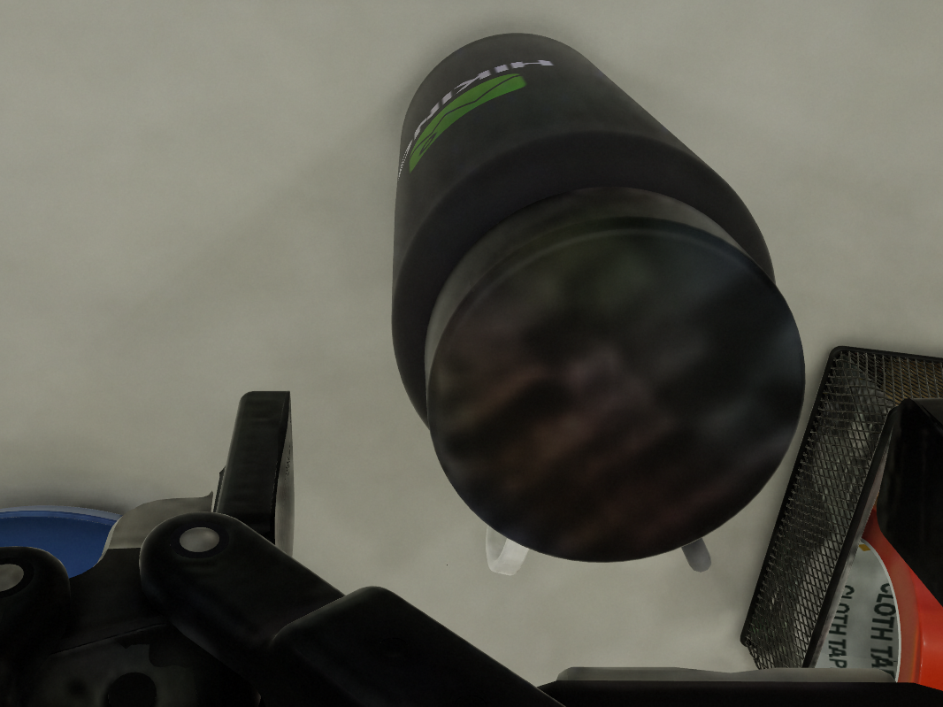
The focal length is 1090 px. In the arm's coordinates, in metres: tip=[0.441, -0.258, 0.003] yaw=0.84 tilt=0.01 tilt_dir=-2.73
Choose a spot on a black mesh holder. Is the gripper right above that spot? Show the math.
Black mesh holder: at (870, 362)
Going straight down, the gripper lands at: (556, 354)
Error right in the image ≈ 0.165 m
Error up in the image ≈ -0.096 m
Image right, in the arm's axes = (cos(yaw), sin(yaw)) = (cos(0.84), sin(0.84)) = (0.667, 0.745)
Image up, in the arm's axes = (-sin(yaw), cos(yaw)) = (-0.745, 0.667)
Move = error right × image right + error up × image up = 0.165 × (0.667, 0.745) + (-0.096) × (-0.745, 0.667) = (0.182, 0.059) m
Target = tip + move = (0.441, -0.258) + (0.182, 0.059) = (0.623, -0.199) m
Length of the move = √(0.182² + 0.059²) = 0.191 m
Lined up (within 0.02 m)? 0.191 ≥ 0.02, so no
